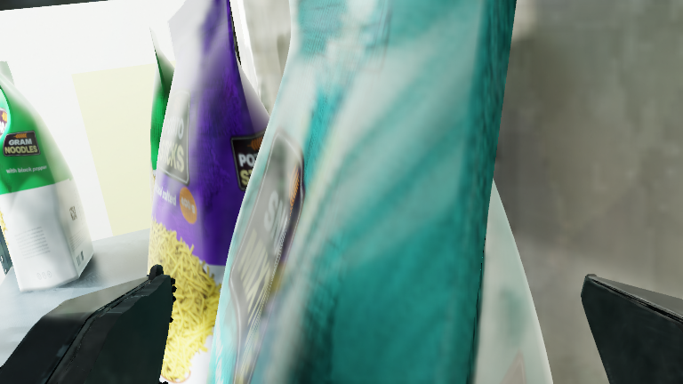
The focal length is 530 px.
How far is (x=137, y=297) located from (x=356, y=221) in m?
0.038

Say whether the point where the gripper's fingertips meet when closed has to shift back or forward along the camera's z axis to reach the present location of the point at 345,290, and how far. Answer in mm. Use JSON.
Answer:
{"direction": "back", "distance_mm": 32}

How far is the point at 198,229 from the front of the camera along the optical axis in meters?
0.309

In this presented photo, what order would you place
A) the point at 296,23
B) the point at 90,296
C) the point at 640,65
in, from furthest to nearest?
the point at 640,65 > the point at 296,23 > the point at 90,296

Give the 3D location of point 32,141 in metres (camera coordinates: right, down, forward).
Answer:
(-0.364, -0.059, 0.628)

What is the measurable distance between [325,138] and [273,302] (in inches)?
1.35

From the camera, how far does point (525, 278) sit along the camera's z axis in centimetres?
9.1

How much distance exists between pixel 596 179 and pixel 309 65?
0.163m

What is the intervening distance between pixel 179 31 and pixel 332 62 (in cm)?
32.2

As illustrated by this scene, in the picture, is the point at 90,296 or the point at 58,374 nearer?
the point at 58,374

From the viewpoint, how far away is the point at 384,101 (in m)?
0.066

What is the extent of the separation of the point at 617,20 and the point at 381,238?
0.198m

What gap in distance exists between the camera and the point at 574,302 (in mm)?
275

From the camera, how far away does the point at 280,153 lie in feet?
0.519

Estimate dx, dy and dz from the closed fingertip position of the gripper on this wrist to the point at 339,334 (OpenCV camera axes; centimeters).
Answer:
(-0.7, 0.2, -3.0)

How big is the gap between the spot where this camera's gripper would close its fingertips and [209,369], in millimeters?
91

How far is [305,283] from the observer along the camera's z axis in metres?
0.086

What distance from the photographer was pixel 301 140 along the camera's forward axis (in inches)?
5.36

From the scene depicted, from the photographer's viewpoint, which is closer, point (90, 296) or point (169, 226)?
point (90, 296)

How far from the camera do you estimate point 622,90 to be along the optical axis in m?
0.220

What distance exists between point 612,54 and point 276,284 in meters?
0.185

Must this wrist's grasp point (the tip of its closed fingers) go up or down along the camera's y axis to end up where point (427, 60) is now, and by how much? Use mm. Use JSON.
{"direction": "up", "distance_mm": 32}

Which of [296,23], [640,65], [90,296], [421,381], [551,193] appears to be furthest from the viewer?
[551,193]

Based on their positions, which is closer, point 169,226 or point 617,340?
point 617,340

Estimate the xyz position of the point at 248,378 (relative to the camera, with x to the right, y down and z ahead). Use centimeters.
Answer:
(-1.9, 3.8, 10.9)

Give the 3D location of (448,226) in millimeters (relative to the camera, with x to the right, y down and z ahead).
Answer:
(11, 3, 53)

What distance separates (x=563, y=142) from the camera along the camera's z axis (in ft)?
0.846
